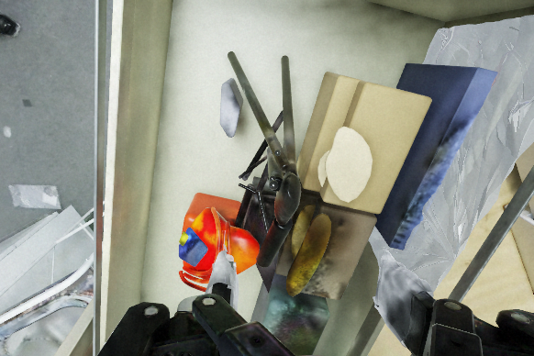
the small grey block at 228,89 offset from fingertips ... Left 4.3 cm, up 10.2 cm, forward 22.5 cm.
hand lateral shift for the spot at pixel 244,210 ... Left 2.5 cm.
wrist-cam vertical offset from the gripper axis to the small black tripod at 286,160 ... Up 4.0 cm.
